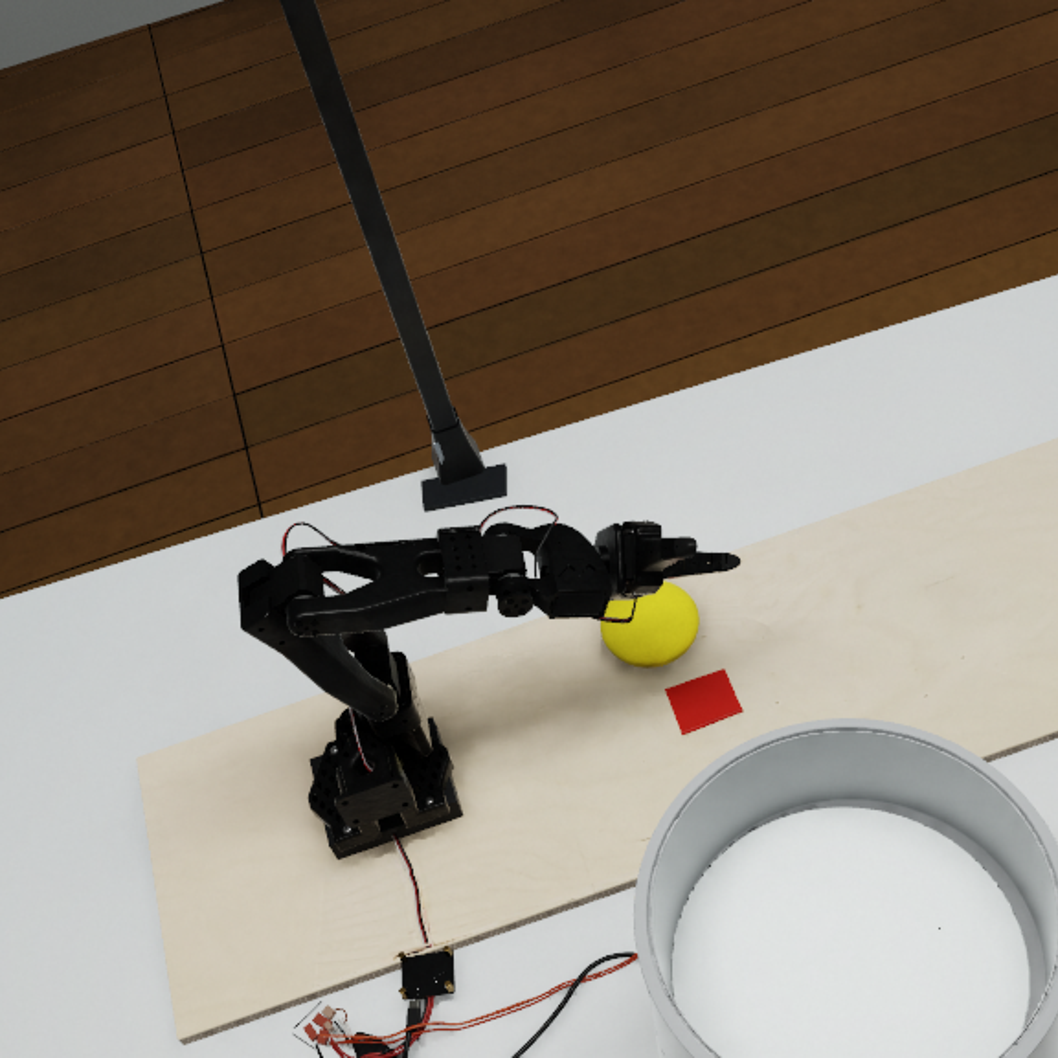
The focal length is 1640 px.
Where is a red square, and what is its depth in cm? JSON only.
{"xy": [689, 697], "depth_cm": 125.5}
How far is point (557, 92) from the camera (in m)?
2.908
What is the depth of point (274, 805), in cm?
126.8
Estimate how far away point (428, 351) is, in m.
1.330
